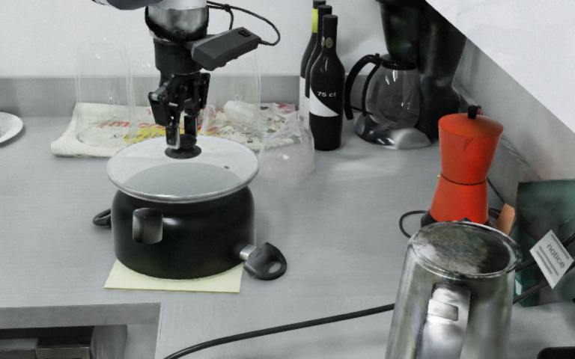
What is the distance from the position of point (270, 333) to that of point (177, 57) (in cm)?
42.0

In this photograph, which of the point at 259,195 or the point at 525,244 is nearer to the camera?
the point at 525,244

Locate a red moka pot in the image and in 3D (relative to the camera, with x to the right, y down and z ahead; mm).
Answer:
(459, 175), at (280, -7, 1207)

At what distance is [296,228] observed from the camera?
132.4 centimetres

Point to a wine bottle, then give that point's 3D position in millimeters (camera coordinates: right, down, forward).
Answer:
(322, 111), at (74, -145, 1582)

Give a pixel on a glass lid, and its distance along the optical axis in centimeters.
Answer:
(132,172), 114.5 centimeters

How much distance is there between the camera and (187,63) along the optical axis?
1094 millimetres

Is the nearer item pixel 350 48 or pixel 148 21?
pixel 148 21

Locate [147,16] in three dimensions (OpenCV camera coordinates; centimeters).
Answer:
(-20.3, -23.8, 107.4)

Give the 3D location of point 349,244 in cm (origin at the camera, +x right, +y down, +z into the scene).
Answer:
(10.7, 11.2, 127.9)

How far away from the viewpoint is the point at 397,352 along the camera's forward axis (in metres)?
0.826

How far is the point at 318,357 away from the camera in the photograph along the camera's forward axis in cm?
101.3

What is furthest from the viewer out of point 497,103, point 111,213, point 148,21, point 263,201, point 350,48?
point 350,48

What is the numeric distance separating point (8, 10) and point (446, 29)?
38.45 inches

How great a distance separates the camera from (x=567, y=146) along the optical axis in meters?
1.197

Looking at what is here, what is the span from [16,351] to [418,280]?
743 mm

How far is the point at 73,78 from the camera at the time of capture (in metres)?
1.743

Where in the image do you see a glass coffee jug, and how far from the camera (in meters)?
(389, 87), 1.629 meters

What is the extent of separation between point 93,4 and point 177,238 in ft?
2.596

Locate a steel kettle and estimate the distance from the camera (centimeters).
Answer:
(445, 275), 75.4 centimeters

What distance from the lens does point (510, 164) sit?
1.396m

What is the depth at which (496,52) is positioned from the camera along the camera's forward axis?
0.582 meters

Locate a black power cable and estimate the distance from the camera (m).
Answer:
(308, 324), 0.989 m
